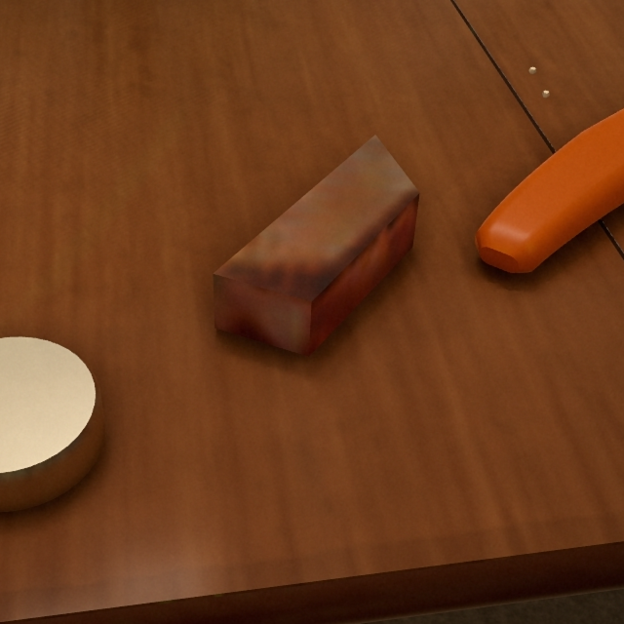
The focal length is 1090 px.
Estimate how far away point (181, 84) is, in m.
0.32
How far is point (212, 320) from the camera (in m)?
0.24
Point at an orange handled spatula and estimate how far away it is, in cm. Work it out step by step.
Location: (597, 165)
Endpoints: (565, 144), (613, 209)
Size in pixels = √((613 - 565)² + (209 - 144)²) = 81 px
Real size ≈ 2.0 cm
Distance = focal length × real size / size in pixels = 1090 × 2.0 / 81 = 26.9 cm
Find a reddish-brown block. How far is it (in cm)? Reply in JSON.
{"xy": [331, 277], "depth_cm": 22.9}
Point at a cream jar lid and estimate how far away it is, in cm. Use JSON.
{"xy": [30, 413], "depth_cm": 21.1}
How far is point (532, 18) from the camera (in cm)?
33.8
